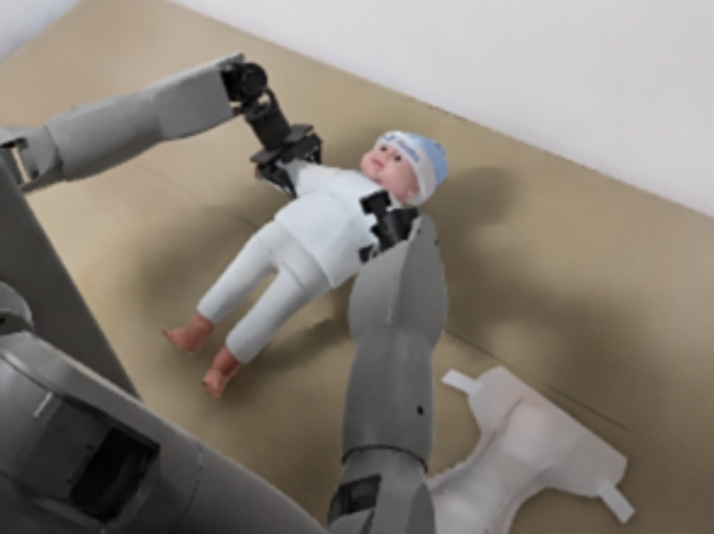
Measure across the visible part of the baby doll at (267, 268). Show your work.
True size ≈ 47.7 cm
Opposite edges: (189, 352), (397, 131)
Size in the image = sqrt((397 - 189)^2 + (352 - 131)^2) = 303 px
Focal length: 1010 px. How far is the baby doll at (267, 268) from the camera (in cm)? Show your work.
Distance from the camera = focal length * true size / size in the image = 1010 * 47.7 / 303 = 159.0 cm
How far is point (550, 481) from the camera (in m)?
1.35
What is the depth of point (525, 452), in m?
1.39
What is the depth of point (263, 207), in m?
1.81
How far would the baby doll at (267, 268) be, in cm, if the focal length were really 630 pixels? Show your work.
Distance from the camera = focal length * true size / size in the image = 630 * 47.7 / 303 = 99.2 cm
